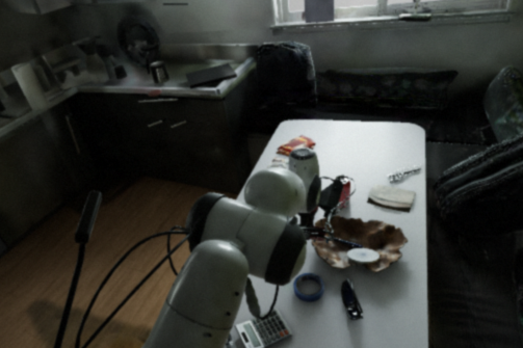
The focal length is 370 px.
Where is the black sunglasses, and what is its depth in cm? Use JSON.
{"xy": [348, 288], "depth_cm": 116.5}
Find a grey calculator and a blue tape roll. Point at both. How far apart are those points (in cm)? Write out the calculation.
Grey calculator: at (264, 338), depth: about 107.4 cm
Blue tape roll: at (320, 292), depth: about 116.2 cm
Offset in the image plane: about 20.7 cm
Depth offset = 116.2 - 107.4 = 8.8 cm
Distance = sqrt(offset in the image plane^2 + depth offset^2) = sqrt(20.7^2 + 8.8^2) = 22.5 cm
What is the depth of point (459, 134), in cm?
220.1
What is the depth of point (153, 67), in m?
2.46
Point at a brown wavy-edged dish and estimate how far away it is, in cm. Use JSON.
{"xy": [386, 234], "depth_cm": 129.4}
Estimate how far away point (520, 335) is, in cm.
119.5
